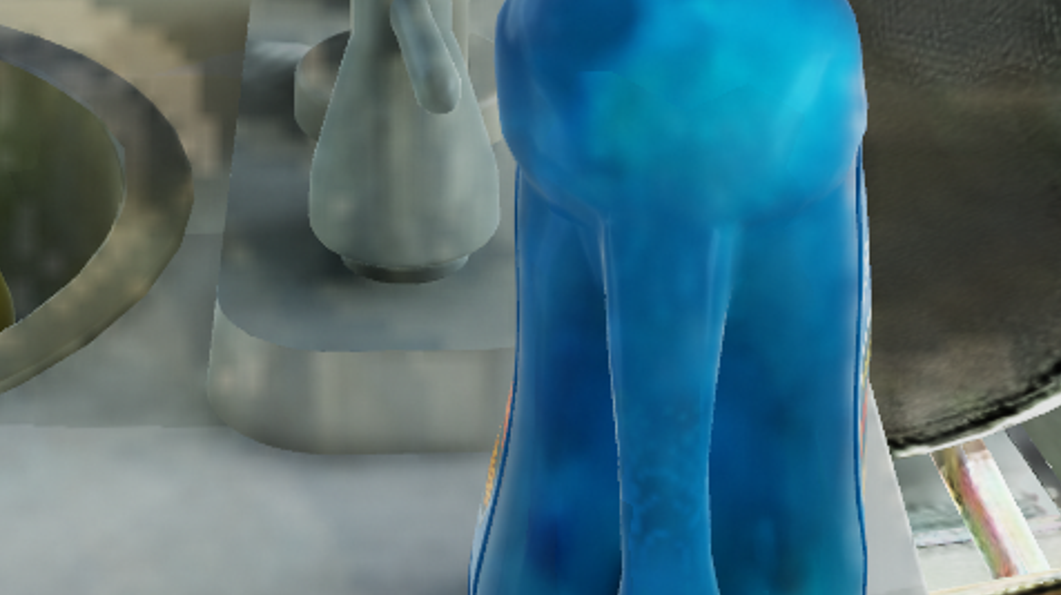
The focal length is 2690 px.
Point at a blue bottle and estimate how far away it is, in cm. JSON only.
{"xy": [689, 569], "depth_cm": 27.8}
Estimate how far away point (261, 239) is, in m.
0.408
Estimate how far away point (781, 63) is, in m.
0.278
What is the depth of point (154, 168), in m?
0.457
